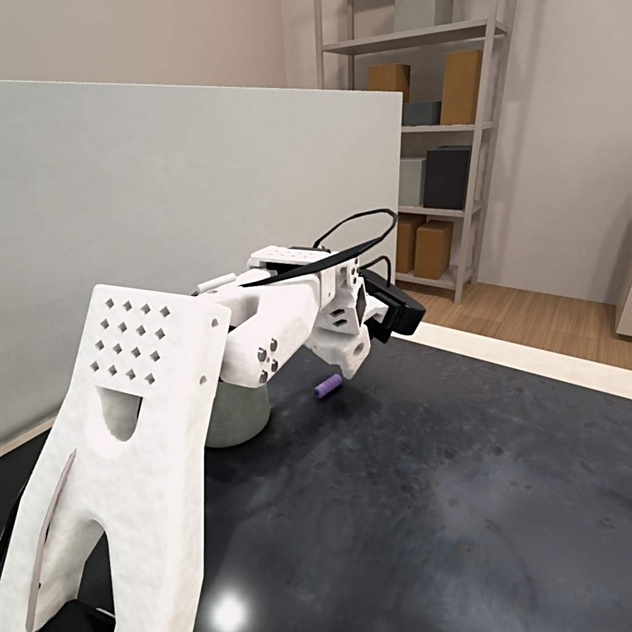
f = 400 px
Checking the point at x=289, y=538 against the point at x=94, y=229, the farther from the camera turns out to be the point at x=94, y=229.
Ranking the point at x=516, y=335 and the point at x=176, y=508 by depth, the farther comes out as the point at x=516, y=335.
The point at x=381, y=134 lies at roughly 92.2 cm from the camera.
In this image, the depth of the point at x=323, y=586 is roughly 27.0 cm.
Seen from the camera, the point at x=318, y=610 lies at a depth of 25.7 cm.
The segment joining the point at x=318, y=610 and the point at x=289, y=538 has a length of 5.4 cm.
The real-world distance between the point at x=176, y=508 and the point at x=516, y=335 is approximately 213.1 cm.
